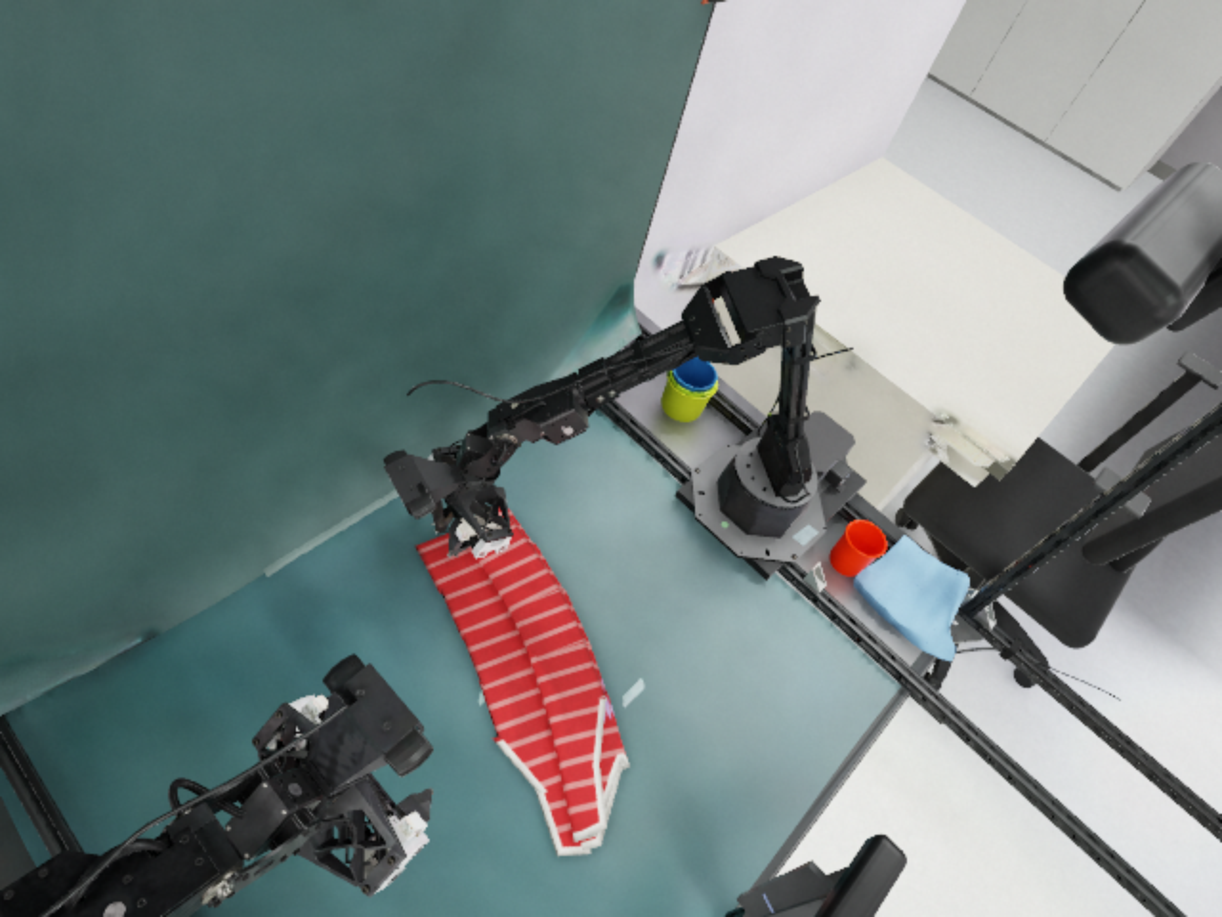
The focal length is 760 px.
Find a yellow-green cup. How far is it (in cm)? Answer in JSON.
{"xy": [688, 404], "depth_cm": 120.2}
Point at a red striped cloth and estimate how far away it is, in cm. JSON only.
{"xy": [552, 742], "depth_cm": 89.0}
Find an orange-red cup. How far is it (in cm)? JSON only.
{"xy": [860, 545], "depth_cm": 113.9}
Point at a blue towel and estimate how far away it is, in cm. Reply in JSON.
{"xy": [925, 597], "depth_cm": 110.4}
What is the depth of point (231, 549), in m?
0.908
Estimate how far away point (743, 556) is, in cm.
107.3
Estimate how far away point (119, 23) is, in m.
0.495
